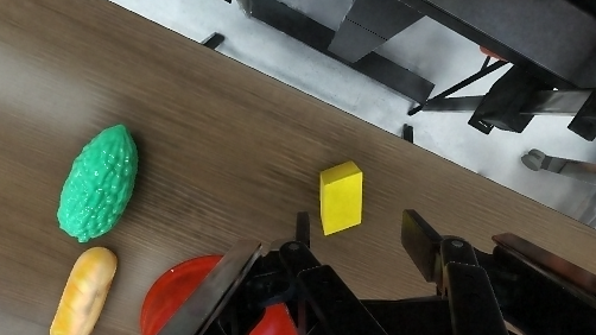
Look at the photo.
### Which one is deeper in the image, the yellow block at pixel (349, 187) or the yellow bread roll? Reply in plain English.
It would be the yellow bread roll.

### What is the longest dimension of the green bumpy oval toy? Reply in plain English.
My estimate is 88 mm.

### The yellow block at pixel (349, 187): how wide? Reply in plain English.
About 30 mm, judging by the image.

